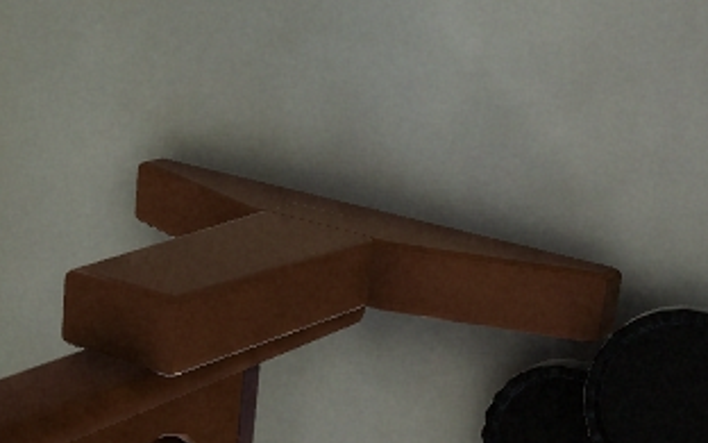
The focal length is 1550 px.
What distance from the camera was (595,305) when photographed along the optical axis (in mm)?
261

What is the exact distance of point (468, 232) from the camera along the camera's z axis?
10.93 inches

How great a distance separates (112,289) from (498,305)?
70 mm

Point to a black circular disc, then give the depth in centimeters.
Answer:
(675,425), 25.5 centimeters

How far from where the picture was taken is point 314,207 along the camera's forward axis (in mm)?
284

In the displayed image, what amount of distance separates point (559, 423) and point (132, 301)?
0.277ft

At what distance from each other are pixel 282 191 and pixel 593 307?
0.066m

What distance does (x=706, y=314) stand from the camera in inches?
9.90

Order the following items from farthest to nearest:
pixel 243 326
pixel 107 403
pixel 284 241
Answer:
pixel 284 241
pixel 243 326
pixel 107 403

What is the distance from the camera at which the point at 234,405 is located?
0.819 ft

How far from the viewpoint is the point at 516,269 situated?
262 millimetres

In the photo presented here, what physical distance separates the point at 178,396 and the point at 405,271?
0.050 metres

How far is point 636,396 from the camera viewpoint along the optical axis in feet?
0.841

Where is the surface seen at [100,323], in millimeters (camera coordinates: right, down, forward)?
(-38, 15, 231)

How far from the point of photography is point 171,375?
0.741 ft

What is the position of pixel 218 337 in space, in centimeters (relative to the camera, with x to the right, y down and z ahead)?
(-2.0, 1.7, 23.3)

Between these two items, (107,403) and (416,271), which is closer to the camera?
(107,403)

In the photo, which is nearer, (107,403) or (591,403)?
(107,403)
